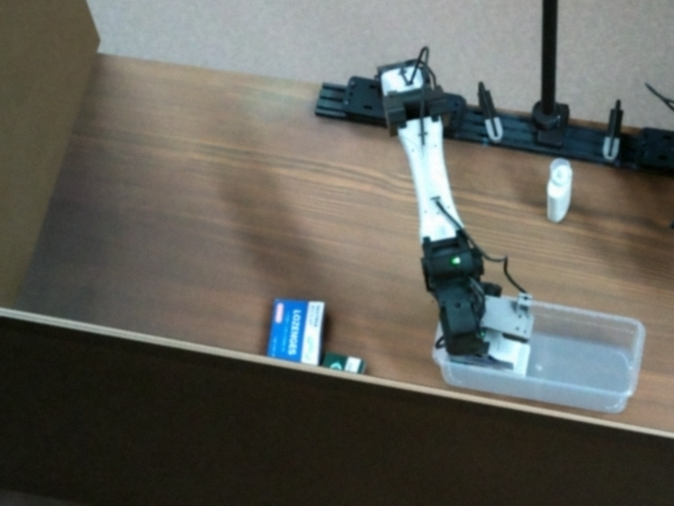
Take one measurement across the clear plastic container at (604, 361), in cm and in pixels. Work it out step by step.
True size ~ 15.3 cm
Opposite edges: (529, 398), (546, 303)
Apparent size = sqrt((546 - 529)**2 + (398 - 303)**2) = 97 px
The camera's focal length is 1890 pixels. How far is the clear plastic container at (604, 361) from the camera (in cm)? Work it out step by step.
Depth = focal length * true size / apparent size = 1890 * 15.3 / 97 = 298.1 cm
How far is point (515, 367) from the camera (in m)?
2.978
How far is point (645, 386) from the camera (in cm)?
298.6
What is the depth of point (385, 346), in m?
3.029
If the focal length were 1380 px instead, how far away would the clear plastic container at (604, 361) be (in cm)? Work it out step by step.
Depth = focal length * true size / apparent size = 1380 * 15.3 / 97 = 217.7 cm
